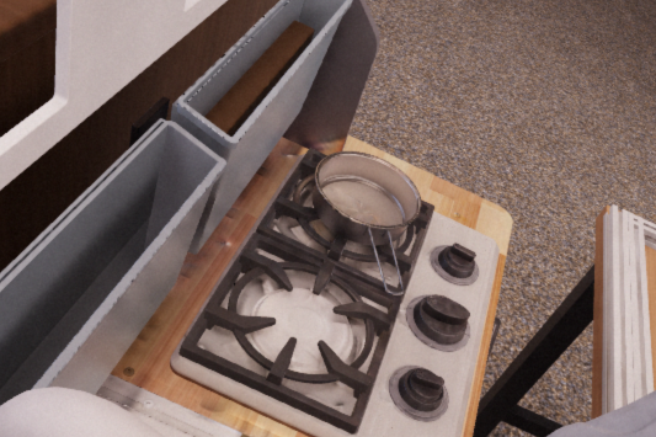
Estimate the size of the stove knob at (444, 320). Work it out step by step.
Physical span ~ 4.7 cm
Edges: (414, 306), (465, 331)
Apparent span = sqrt((465 - 414)**2 + (331 - 306)**2) = 57 px
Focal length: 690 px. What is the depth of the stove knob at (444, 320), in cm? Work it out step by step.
Distance from the camera = focal length * physical span / apparent span = 690 * 4.7 / 57 = 56.9 cm
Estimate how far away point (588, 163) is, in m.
2.015
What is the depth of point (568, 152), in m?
2.017
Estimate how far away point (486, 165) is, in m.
1.819
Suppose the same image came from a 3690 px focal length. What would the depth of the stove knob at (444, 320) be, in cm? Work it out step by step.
Distance from the camera = focal length * physical span / apparent span = 3690 * 4.7 / 57 = 304.3 cm
